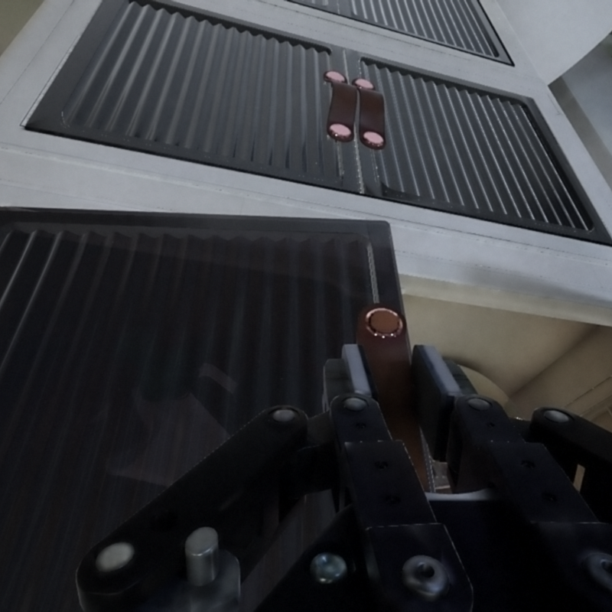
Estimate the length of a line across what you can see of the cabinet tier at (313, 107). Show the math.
Physical size ≈ 45.3 cm
Edges: (4, 50), (592, 160)
Size in pixels = sqrt((592 - 4)^2 + (160 - 50)^2) = 598 px
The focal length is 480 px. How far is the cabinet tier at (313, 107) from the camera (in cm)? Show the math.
Distance = focal length * physical size / size in pixels = 480 * 45.3 / 598 = 36.4 cm
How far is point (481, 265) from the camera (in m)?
0.293
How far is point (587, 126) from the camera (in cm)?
86.4
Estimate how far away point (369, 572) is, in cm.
7.2
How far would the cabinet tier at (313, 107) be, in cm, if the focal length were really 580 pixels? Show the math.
Distance = focal length * physical size / size in pixels = 580 * 45.3 / 598 = 43.9 cm
